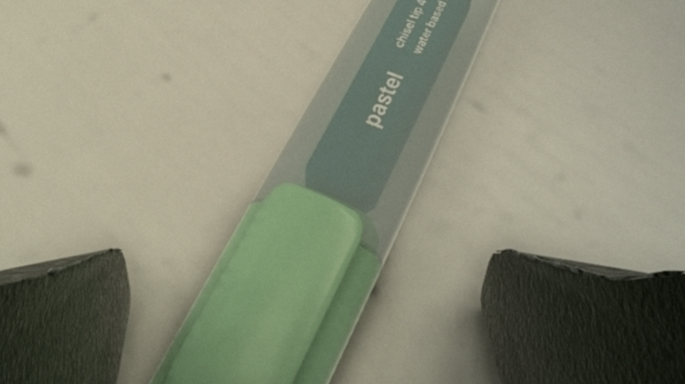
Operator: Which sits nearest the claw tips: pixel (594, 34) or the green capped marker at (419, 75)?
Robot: green capped marker at (419, 75)
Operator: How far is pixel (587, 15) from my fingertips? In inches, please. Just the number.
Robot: 3.5
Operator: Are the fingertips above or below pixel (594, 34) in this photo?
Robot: below
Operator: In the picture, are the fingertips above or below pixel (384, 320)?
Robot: above
